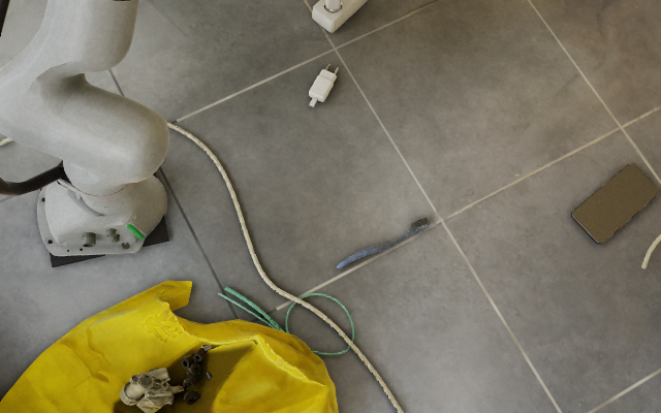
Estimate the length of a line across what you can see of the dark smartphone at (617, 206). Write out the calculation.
Physical size ≈ 7.7 cm
Edges: (600, 187), (629, 219)
Size in the image = sqrt((629 - 600)^2 + (219 - 187)^2) = 43 px
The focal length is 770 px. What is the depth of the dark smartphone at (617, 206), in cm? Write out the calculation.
Distance = focal length * physical size / size in the image = 770 * 7.7 / 43 = 137.9 cm
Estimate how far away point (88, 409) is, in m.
1.247
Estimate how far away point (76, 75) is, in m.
1.035
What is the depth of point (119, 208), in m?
1.241
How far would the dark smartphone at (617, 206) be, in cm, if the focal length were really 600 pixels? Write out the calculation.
Distance = focal length * physical size / size in the image = 600 * 7.7 / 43 = 107.4 cm
